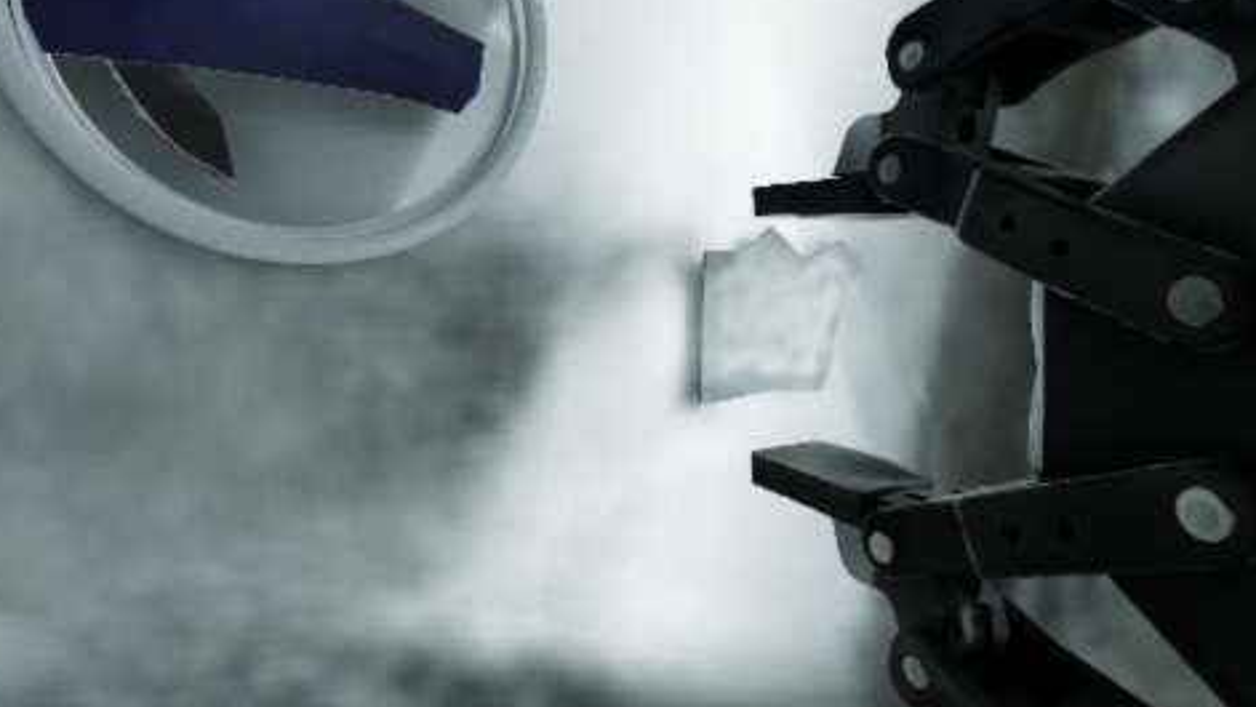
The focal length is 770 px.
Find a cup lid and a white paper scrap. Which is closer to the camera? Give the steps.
Cup lid: at (388, 81), depth ≈ 14.4 cm
White paper scrap: at (790, 300), depth ≈ 20.7 cm
Comparison: 14.4 < 20.7
Closer to the camera: cup lid
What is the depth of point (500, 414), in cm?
16.6
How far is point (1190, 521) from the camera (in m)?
0.090
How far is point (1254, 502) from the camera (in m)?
0.086
